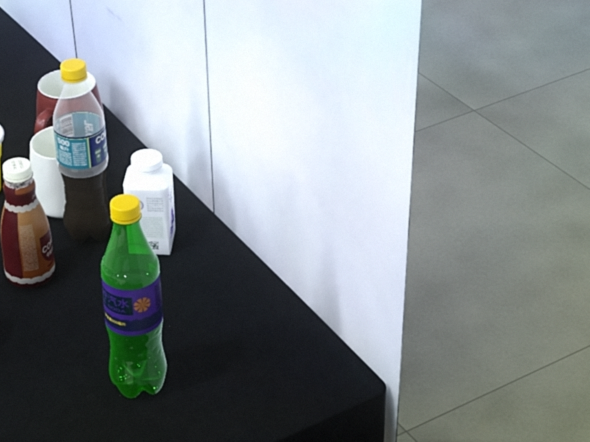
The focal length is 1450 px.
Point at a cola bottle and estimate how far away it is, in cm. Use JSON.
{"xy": [73, 130], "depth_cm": 172.1}
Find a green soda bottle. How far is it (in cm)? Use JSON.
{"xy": [147, 368], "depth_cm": 155.5}
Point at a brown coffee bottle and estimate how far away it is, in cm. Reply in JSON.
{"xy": [24, 266], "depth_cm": 172.3}
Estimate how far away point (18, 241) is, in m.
1.71
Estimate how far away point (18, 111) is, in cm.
209.2
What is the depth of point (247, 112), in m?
1.70
